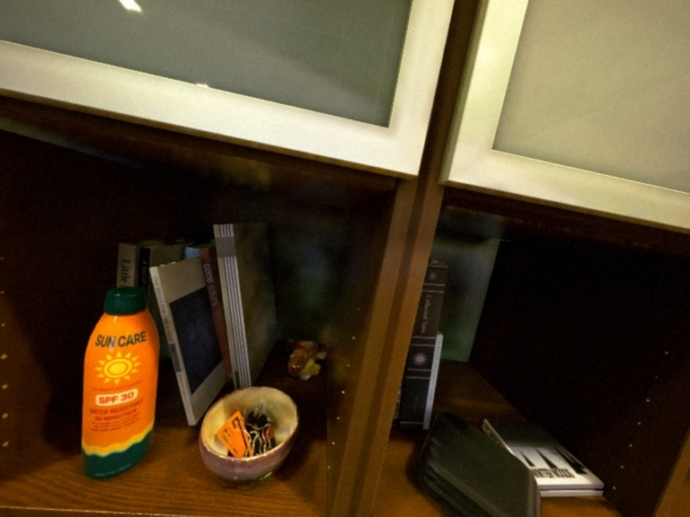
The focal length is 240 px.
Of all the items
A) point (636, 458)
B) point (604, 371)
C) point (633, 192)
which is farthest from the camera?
point (604, 371)

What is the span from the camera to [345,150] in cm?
17.2

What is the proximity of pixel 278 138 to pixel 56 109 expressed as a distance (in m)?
0.160

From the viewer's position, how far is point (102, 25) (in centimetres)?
15.5

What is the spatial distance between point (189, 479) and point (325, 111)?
38.7 cm

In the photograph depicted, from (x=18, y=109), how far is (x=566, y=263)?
67.7 cm

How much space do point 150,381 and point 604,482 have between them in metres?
0.590

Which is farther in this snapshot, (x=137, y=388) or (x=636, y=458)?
(x=636, y=458)

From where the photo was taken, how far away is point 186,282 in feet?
1.115

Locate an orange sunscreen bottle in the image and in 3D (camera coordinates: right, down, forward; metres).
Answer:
(108, 355), at (-0.223, 0.092, 0.228)

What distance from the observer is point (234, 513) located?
23.9 cm

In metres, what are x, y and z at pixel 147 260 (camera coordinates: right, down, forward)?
(-0.287, 0.003, 0.352)

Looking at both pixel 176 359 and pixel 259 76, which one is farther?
pixel 176 359

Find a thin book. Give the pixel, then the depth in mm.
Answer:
(184,326), 325 mm

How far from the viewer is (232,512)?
24.0cm

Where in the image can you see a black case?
(486, 472)

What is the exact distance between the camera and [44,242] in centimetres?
24.9

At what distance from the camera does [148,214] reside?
0.388 metres

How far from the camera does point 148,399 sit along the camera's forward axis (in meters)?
0.262

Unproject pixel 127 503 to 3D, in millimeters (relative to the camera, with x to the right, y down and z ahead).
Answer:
(-209, 236, 232)
